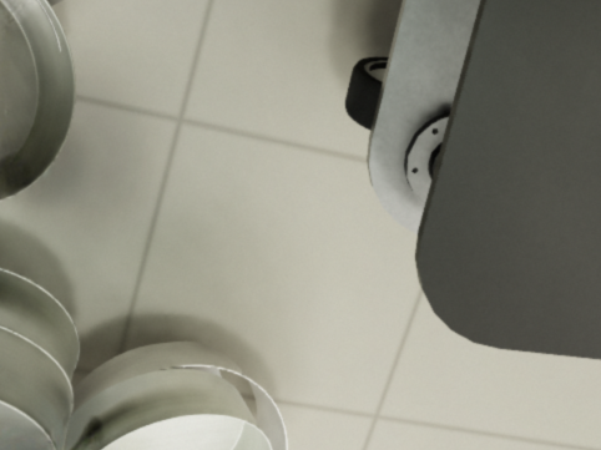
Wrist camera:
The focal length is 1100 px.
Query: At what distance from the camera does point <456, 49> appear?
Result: 86.5 centimeters
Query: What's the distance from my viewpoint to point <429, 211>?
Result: 72.7 centimeters
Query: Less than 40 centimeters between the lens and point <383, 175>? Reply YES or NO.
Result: NO
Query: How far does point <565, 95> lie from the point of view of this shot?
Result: 70.4 centimeters
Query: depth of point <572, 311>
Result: 77.7 centimeters
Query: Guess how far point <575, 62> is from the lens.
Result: 69.5 centimeters
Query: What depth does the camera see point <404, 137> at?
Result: 89.2 centimeters
